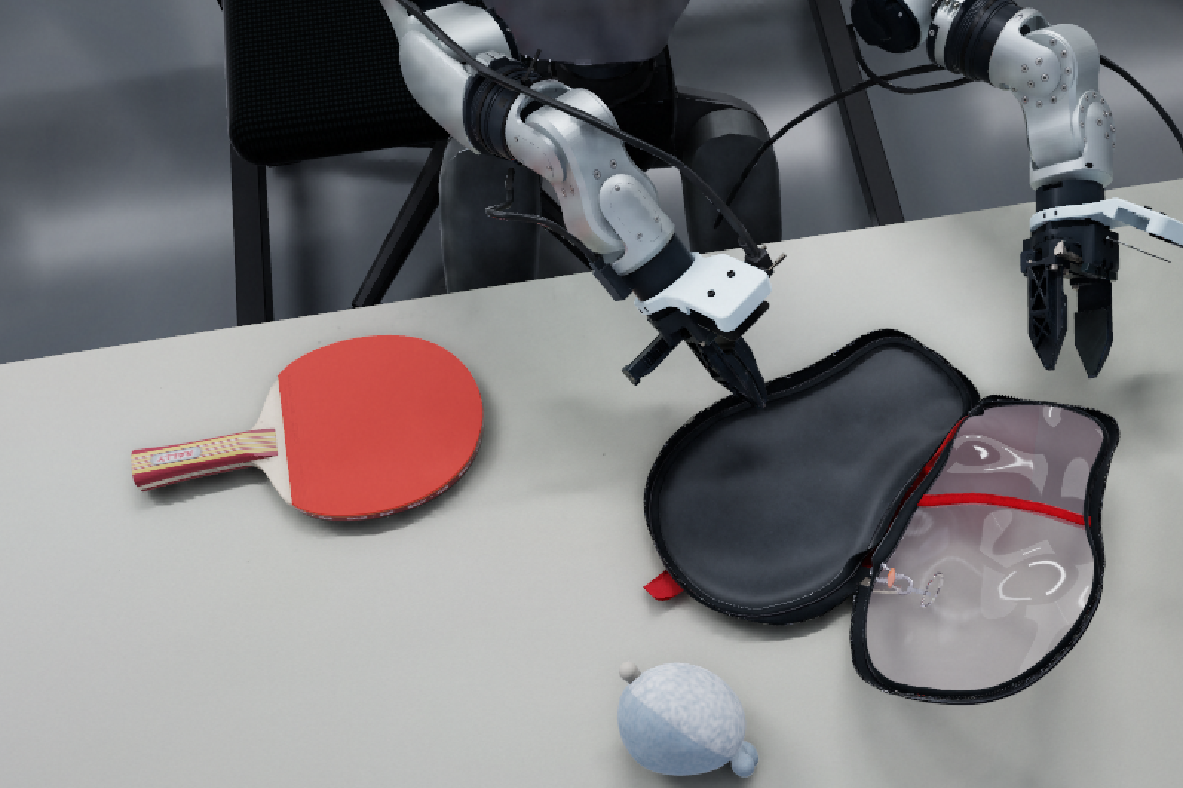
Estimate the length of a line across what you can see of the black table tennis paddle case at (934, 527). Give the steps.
Actual size ~ 33.7 cm
Opposite edges: (680, 427), (1101, 594)
Size in the image = sqrt((1101 - 680)**2 + (594 - 427)**2) = 453 px
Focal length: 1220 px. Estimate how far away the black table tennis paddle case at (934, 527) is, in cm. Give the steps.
Distance = focal length * actual size / size in the image = 1220 * 33.7 / 453 = 90.8 cm
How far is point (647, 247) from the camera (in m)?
0.822
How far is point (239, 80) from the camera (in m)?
1.443
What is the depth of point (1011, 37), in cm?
89.5
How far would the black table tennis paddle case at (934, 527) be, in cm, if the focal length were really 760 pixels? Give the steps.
Distance = focal length * actual size / size in the image = 760 * 33.7 / 453 = 56.5 cm
